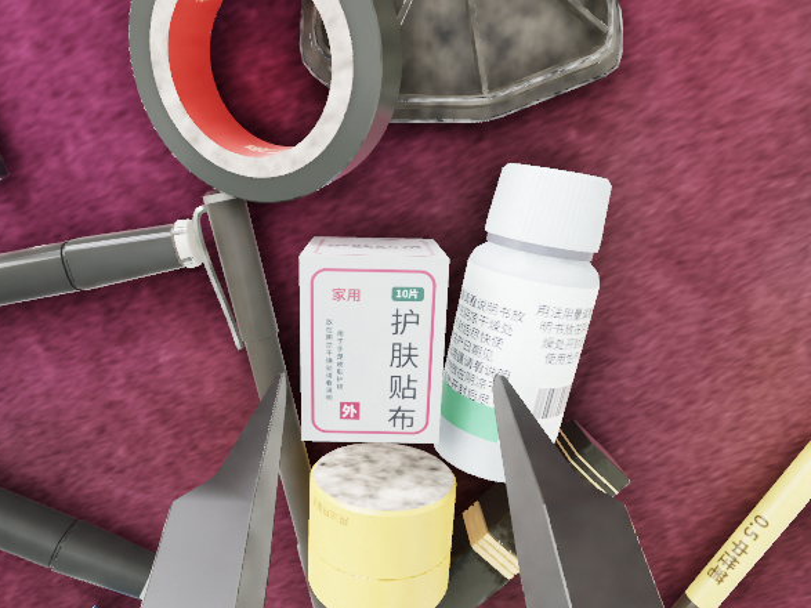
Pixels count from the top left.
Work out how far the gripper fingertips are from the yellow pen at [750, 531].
14.2 centimeters
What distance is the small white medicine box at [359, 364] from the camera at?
13.3 centimeters
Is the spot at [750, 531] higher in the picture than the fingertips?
no
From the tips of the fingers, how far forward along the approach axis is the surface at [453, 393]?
1.8 centimeters
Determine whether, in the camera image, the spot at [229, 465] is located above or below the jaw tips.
below
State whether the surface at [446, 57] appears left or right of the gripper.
right
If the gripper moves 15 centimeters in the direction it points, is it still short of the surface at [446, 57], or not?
no
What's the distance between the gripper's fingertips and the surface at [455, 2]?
8.9 centimeters
